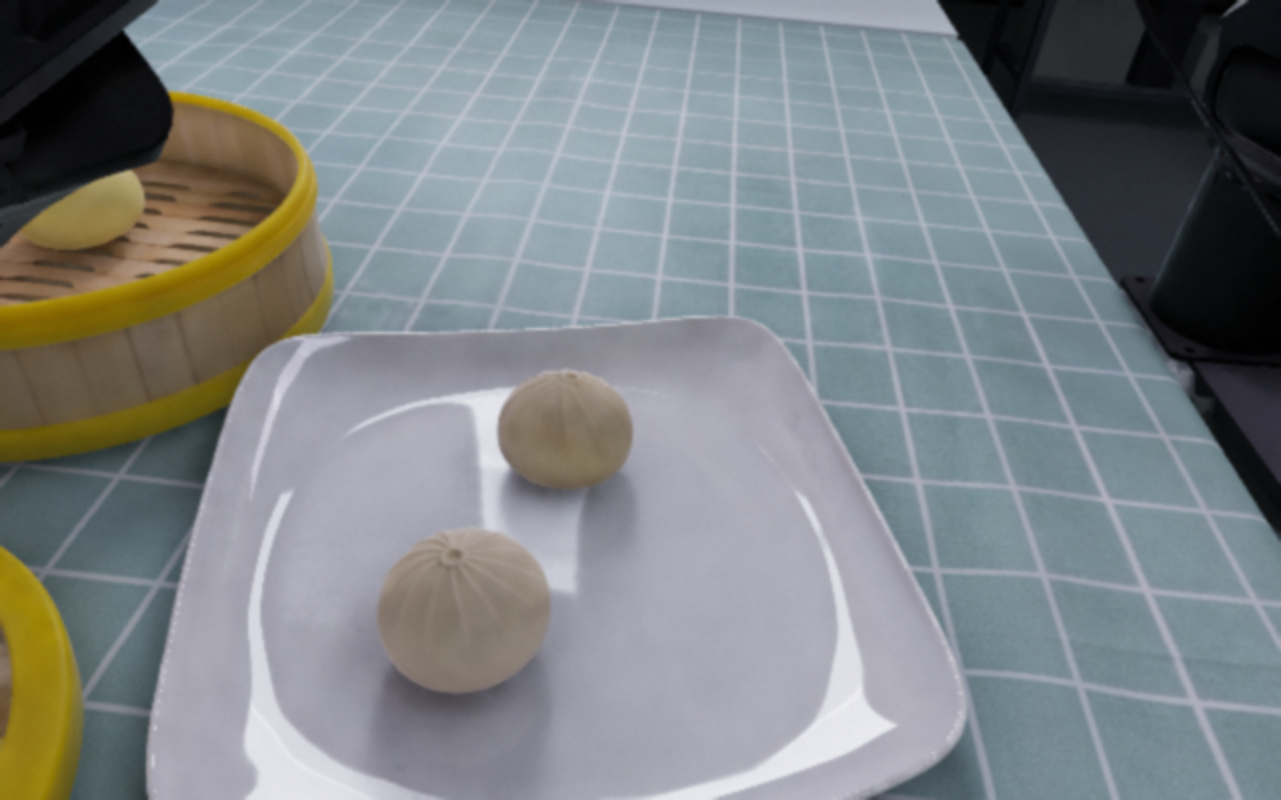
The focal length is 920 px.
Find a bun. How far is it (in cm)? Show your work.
Pixel: (431, 605)
Edges: (402, 672), (526, 548)
Span in the image = sqrt((526 - 402)^2 + (672 - 548)^2) = 175 px
Actual span ≈ 5.0 cm
Depth = focal length * actual span / span in the image = 920 * 5.0 / 175 = 26.3 cm
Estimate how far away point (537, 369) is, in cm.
41.1
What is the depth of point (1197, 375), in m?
0.469
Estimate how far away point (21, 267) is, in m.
0.413
